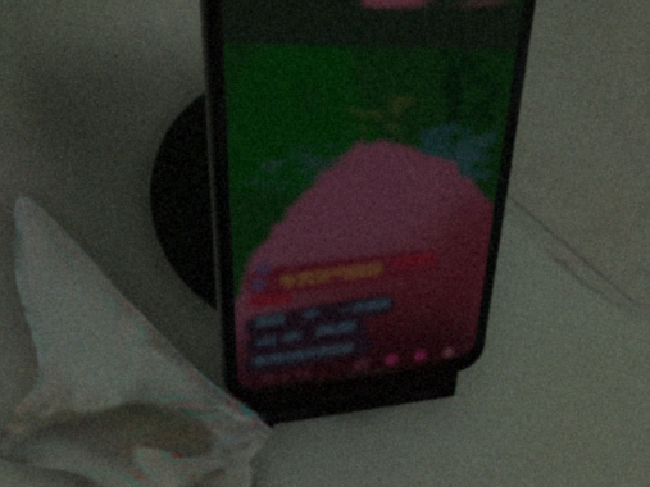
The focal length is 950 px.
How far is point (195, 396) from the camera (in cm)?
27.6
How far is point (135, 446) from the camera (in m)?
0.282
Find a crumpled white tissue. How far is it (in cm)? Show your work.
Location: (87, 404)
Edges: (36, 466), (160, 332)
Apparent size = √((160 − 36)² + (466 − 332)²) = 183 px
Physical size ≈ 5.8 cm
Distance from the camera = focal length × physical size ÷ apparent size = 950 × 5.8 ÷ 183 = 30.1 cm
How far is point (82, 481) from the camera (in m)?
0.300
